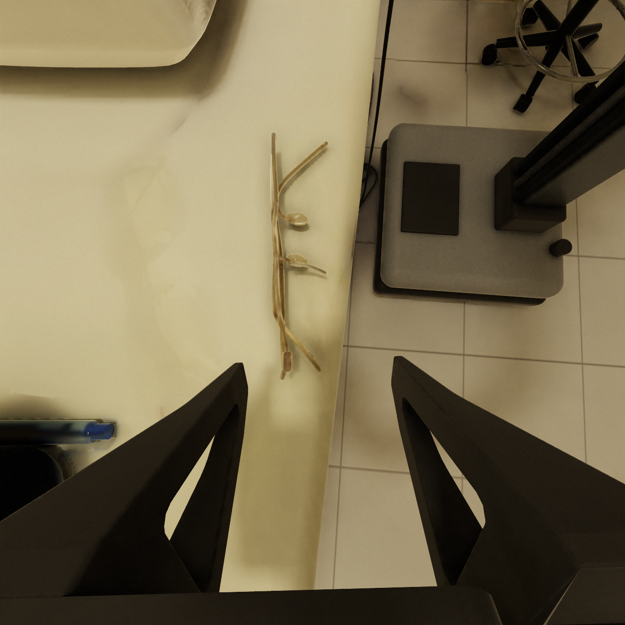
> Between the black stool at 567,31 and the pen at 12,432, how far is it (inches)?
Approx. 59.6in
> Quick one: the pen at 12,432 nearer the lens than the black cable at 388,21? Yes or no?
Yes
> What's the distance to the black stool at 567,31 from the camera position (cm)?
Approx. 95.2cm
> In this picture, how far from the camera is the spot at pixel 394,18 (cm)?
Approx. 113.6cm
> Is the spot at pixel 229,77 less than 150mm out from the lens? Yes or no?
No
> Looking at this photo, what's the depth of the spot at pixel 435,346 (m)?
Approx. 0.976m
